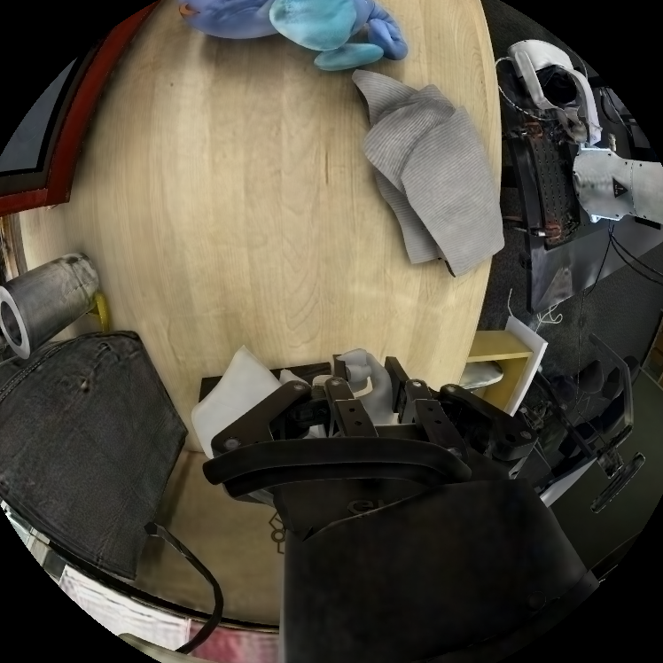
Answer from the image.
The grey metal cylinder at pixel (62, 287) — depth, in inches?
~7.8 inches.

Camera distance of the grey folded cloth at pixel (407, 129), in inches?
~7.2 inches.

How far into the scene is pixel (511, 250), counting from the camera, in inches?
~44.8 inches.

Estimate how far the dark grey bag at pixel (98, 428) lies from the grey folded cloth at pixel (407, 129) in the physical scene. Measure in inches.
~18.8 inches.

Estimate depth: pixel (498, 286). Measure in inches.
~48.9 inches.

What distance separates the dark grey bag at pixel (98, 428) from the camera, in inches?
~8.2 inches.

Please estimate how far pixel (123, 197) lies from the grey metal cylinder at pixel (62, 287). Measure in inches.
~5.7 inches.

Camera distance of pixel (465, 387), in inches?
~20.3 inches.

